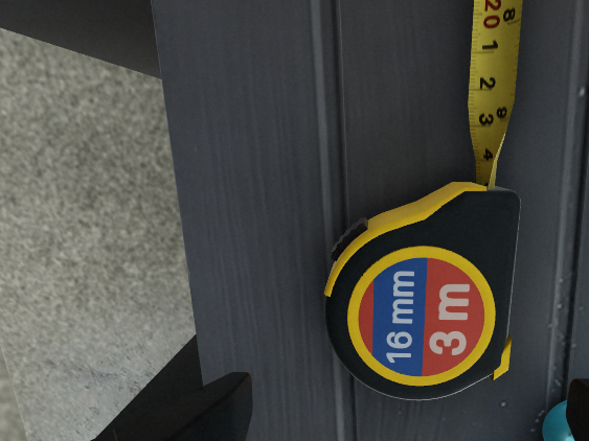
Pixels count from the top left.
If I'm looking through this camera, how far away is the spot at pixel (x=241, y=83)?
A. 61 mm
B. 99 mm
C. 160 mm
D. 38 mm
C.
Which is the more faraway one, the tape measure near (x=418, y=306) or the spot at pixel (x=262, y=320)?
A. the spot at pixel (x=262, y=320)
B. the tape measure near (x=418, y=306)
A.
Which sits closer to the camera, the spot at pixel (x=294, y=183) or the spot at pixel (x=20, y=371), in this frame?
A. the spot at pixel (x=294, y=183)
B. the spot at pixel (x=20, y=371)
A.
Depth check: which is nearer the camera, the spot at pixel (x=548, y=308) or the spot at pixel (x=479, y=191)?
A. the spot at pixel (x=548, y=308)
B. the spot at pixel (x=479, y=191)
B.
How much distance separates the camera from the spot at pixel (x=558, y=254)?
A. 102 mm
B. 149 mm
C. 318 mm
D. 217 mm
B.
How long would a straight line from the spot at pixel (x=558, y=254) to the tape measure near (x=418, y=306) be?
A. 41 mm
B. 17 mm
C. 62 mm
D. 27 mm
C.
